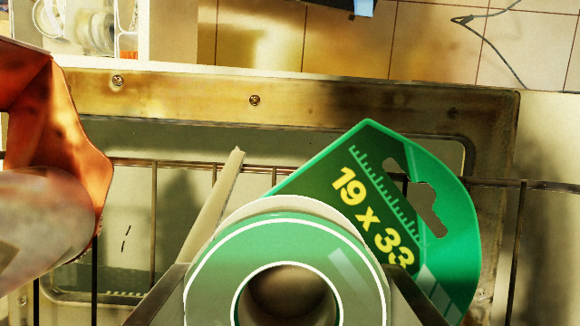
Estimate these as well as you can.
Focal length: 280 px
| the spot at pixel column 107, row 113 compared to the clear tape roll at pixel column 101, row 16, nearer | The spot at pixel column 107, row 113. |
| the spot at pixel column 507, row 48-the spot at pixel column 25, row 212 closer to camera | The spot at pixel column 25, row 212. |
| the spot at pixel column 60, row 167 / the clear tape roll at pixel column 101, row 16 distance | 34.9 centimeters. |
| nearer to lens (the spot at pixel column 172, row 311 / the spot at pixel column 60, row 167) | The spot at pixel column 172, row 311. |
